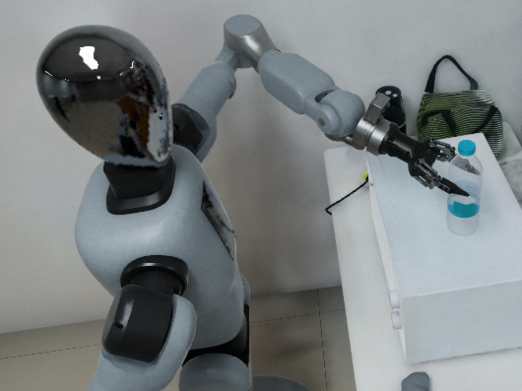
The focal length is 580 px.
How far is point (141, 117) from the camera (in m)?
0.817
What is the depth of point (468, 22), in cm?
166.3
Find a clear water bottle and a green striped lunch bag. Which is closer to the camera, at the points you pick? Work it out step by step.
Clear water bottle: pixel (468, 170), depth ≈ 108.2 cm
Green striped lunch bag: pixel (443, 112), depth ≈ 166.1 cm
Comparison: 108.2 < 166.1
Answer: clear water bottle
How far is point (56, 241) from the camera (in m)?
2.138
